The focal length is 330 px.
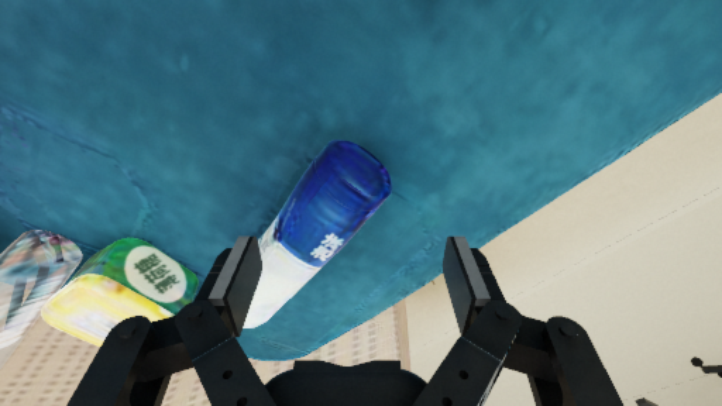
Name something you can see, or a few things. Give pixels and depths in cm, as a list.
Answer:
- yellow-lidded tub (130, 269): 25.0 cm

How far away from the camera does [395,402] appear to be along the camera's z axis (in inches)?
3.41

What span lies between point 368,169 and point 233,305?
109 millimetres

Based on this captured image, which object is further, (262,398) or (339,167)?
(339,167)

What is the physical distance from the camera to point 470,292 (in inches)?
4.63

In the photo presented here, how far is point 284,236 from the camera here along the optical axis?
0.693 feet

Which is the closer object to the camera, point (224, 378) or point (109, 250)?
point (224, 378)

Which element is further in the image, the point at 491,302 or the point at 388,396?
the point at 491,302

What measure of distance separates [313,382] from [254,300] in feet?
0.55

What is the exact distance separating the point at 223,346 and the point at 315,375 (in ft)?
0.09

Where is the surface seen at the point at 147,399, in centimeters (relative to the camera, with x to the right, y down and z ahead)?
(-6.7, 6.2, 10.5)

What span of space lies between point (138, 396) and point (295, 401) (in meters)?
0.06

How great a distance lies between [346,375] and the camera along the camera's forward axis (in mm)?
93

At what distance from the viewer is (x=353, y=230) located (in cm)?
20.7

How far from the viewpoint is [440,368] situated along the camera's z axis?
8.8 centimetres

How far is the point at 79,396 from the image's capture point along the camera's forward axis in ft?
0.28

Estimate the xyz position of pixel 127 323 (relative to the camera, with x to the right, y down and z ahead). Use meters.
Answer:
(-0.073, 0.038, 0.104)

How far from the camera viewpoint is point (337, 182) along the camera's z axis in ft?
0.60
